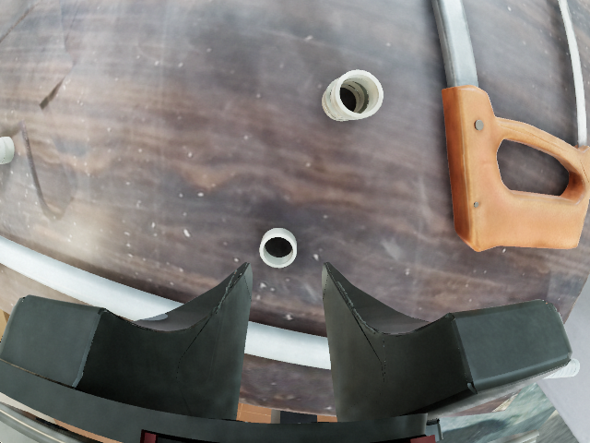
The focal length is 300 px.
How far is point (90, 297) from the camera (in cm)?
17.0
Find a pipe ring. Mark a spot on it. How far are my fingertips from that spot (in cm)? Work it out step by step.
Where the fingertips would meet: pixel (285, 259), depth ≈ 14.1 cm
Pipe ring: pixel (267, 258), depth ≈ 17.5 cm
Forward = object depth - fingertip depth = 17.5 - 14.1 = 3.4 cm
Right of the fingertips ≈ -1.2 cm
Down from the fingertips ≈ 0.4 cm
Distance = √(forward² + right² + down²) = √(3.4² + (-1.2)² + 0.4²) = 3.6 cm
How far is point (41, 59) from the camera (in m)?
0.141
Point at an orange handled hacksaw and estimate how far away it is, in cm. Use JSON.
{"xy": [490, 224], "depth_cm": 15.5}
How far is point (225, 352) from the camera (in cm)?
9.3
